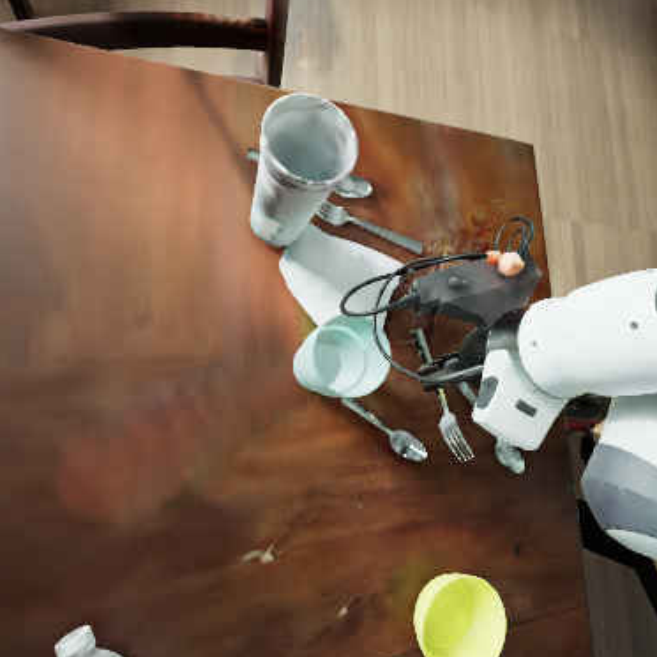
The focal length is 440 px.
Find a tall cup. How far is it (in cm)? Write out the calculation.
Position in the image: (302, 128)
Endpoints: (259, 165), (347, 176)
Size in the image = √((347 − 259)² + (176 − 165)²) = 89 px
True size ≈ 8.7 cm
Distance = focal length × true size / size in the image = 440 × 8.7 / 89 = 43.0 cm
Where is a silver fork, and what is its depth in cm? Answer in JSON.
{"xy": [449, 421], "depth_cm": 59.5}
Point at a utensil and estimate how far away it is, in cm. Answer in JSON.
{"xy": [339, 216], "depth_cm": 62.1}
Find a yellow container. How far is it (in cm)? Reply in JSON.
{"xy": [447, 604], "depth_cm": 58.2}
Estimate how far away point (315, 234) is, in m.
0.603
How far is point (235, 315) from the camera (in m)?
0.552
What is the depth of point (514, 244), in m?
0.730
